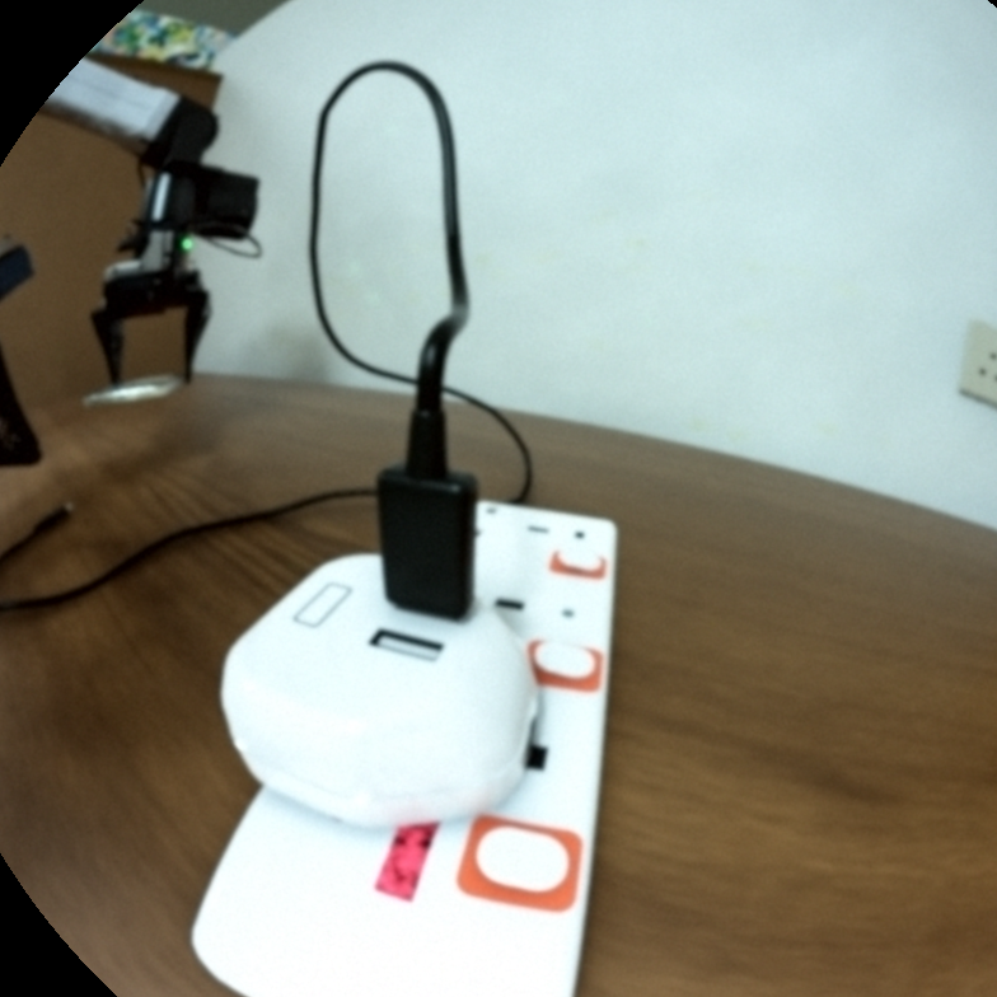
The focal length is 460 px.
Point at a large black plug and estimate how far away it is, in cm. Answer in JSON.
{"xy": [415, 544], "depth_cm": 7.1}
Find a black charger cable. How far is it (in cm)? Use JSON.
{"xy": [445, 336], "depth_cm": 6.5}
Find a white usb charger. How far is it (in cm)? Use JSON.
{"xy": [313, 679], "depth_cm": 5.9}
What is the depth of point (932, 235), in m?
0.316
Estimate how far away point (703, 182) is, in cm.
39.4
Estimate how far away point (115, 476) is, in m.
0.238
